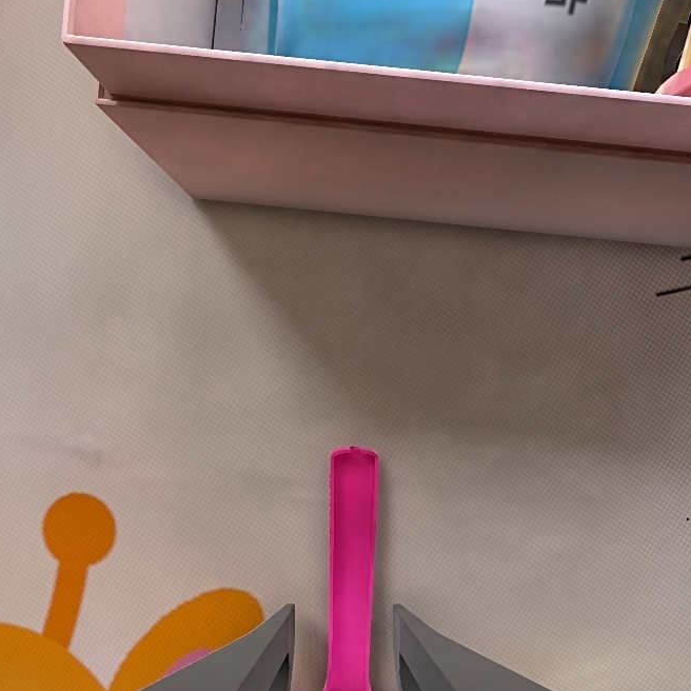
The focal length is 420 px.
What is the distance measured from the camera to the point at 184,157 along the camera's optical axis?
108 millimetres

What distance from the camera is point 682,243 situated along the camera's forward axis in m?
0.138

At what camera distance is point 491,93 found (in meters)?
0.074

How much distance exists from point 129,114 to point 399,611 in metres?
0.147

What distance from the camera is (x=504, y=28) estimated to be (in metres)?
0.099

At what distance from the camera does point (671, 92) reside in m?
0.105

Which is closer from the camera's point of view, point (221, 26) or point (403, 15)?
point (403, 15)

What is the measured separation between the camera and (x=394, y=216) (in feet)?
0.456

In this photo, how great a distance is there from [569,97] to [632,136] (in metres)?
0.021

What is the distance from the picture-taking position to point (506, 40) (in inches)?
3.95

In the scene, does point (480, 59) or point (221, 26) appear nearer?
point (480, 59)

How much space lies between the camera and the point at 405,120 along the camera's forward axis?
8.5cm

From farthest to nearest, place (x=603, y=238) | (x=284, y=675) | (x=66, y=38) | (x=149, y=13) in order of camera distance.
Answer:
(x=603, y=238)
(x=284, y=675)
(x=149, y=13)
(x=66, y=38)

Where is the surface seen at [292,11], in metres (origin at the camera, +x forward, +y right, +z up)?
(0.105, -0.013, 0.084)

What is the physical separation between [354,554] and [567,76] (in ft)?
0.491

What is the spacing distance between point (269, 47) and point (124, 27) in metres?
0.046

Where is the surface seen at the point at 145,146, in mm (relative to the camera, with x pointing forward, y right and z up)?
(104, -50, 50)

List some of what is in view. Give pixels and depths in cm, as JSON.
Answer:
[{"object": "pink toy strainer", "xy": [349, 585], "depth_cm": 13.8}, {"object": "pink box", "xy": [145, 45], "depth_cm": 7.2}]
